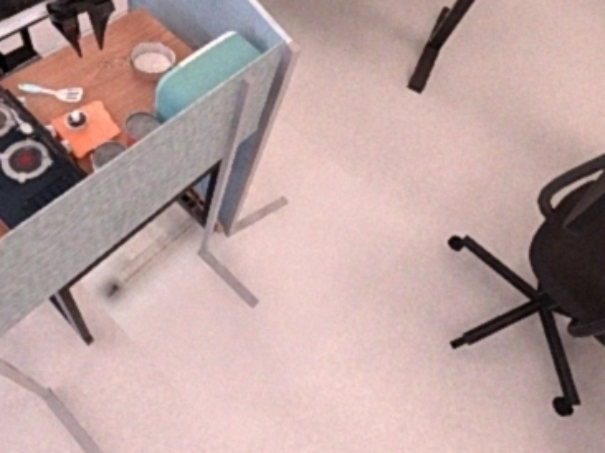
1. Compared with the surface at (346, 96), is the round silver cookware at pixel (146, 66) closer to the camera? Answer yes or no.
Yes.
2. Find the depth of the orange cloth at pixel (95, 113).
0.91 m.
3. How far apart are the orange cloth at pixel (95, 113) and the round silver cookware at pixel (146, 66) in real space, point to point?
0.17 m.
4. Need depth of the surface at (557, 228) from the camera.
1.45 m.
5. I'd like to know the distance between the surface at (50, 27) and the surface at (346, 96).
1.31 m.
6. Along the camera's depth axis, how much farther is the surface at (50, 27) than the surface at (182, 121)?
1.05 m.
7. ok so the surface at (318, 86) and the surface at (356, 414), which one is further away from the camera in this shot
The surface at (318, 86).
